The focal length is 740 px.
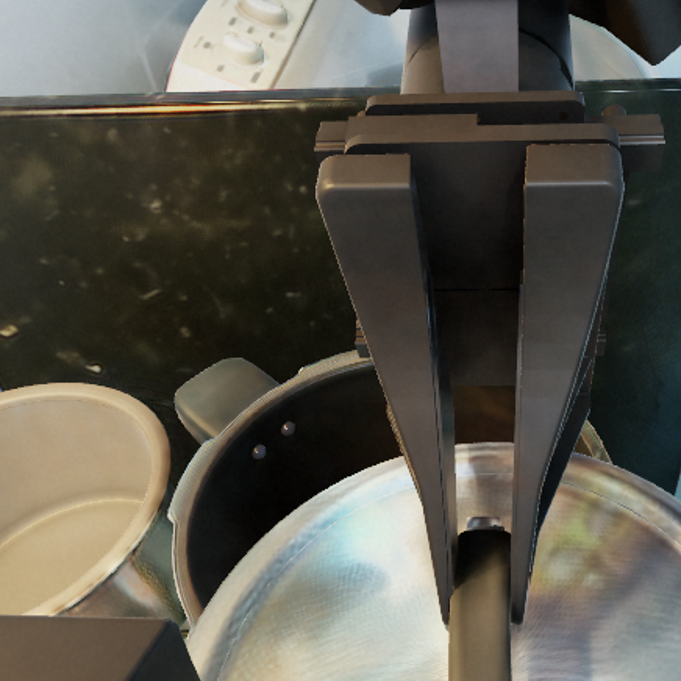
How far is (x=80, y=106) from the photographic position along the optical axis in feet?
1.967

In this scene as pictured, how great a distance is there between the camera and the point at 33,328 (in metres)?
0.757

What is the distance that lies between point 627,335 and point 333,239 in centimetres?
56.3

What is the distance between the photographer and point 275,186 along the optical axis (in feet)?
2.022

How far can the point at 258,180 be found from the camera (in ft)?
2.018

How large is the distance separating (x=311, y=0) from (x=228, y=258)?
641 millimetres

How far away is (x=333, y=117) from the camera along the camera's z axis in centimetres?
57.0

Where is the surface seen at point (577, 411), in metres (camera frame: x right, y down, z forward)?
(0.076, 0.023, 0.223)

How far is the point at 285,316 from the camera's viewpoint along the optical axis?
70.5 centimetres

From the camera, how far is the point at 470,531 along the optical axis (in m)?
0.205

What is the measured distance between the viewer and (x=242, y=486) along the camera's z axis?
43.0 cm

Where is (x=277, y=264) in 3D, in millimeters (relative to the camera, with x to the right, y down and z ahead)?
(-46, -62, 667)

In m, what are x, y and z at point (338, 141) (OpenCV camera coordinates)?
(0.002, -0.045, 0.178)

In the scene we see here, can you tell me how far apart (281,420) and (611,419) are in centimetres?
43.8

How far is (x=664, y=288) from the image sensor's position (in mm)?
621

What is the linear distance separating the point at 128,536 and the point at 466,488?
0.215 metres
